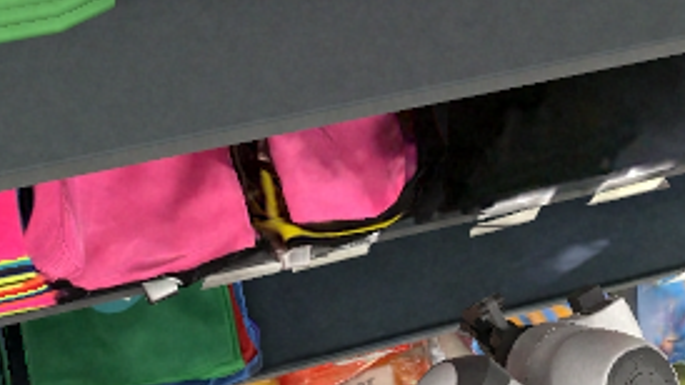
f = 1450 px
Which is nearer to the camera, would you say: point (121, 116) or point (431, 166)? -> point (121, 116)
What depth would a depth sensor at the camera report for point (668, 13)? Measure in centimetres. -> 100.6 cm
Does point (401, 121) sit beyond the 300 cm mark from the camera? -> no
